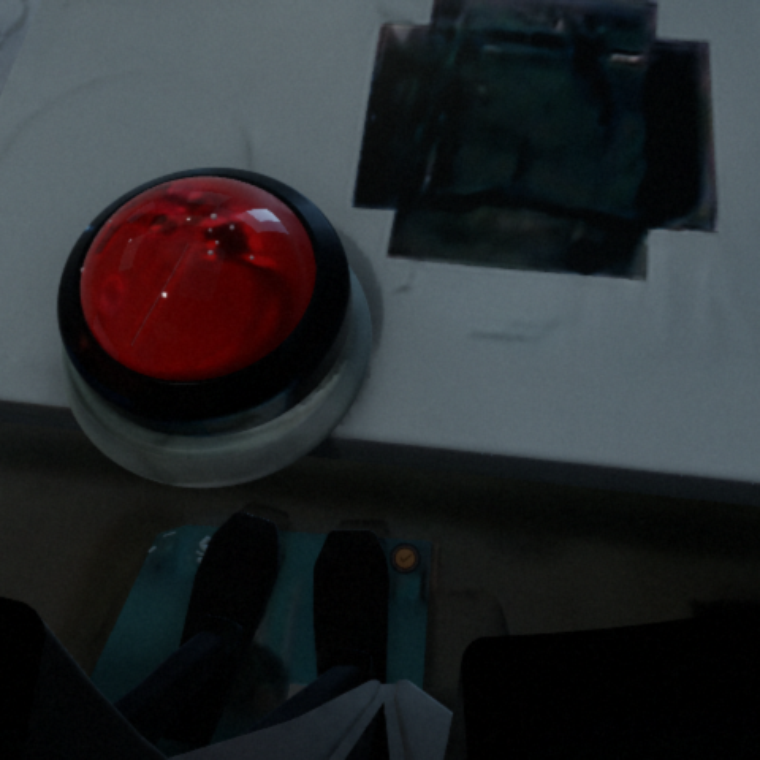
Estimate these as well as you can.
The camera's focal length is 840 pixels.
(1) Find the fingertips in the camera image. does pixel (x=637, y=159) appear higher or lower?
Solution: Higher.
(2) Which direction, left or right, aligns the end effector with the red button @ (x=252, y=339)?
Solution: Left.
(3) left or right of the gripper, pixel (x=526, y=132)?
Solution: Right.
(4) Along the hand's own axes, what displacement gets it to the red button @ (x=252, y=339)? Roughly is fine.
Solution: 0.05 metres to the left, 0.03 metres down and 0.17 metres forward.
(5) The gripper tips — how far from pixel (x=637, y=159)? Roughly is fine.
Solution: 0.30 metres.
